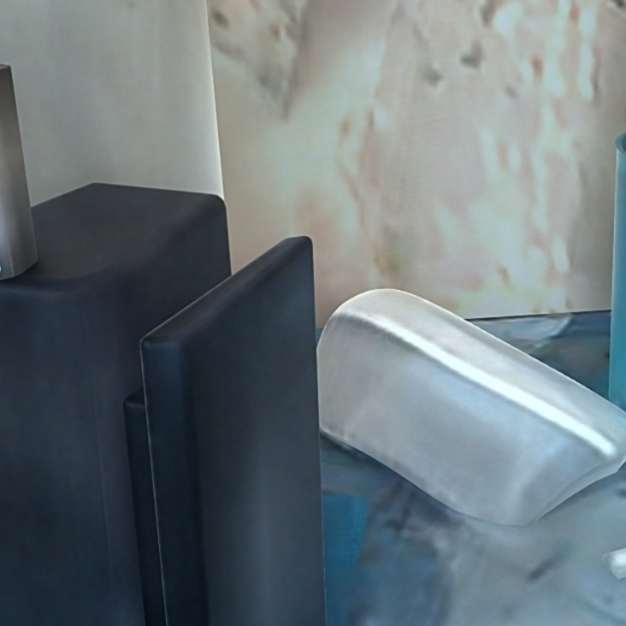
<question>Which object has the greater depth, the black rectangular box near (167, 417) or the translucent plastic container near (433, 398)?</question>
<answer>I think the translucent plastic container.</answer>
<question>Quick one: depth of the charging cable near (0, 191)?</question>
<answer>The charging cable near (0, 191) sits about 14.0 cm away.</answer>
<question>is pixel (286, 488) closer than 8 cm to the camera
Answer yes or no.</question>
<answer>no</answer>
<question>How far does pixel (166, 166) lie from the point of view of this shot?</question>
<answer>The camera is 23.0 cm from pixel (166, 166).</answer>
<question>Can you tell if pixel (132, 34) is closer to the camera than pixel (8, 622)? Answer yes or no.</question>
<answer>no</answer>
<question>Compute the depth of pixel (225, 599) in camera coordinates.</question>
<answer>Estimated at 15.7 cm.</answer>
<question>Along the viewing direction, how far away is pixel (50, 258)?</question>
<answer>About 15.3 cm from the camera.</answer>
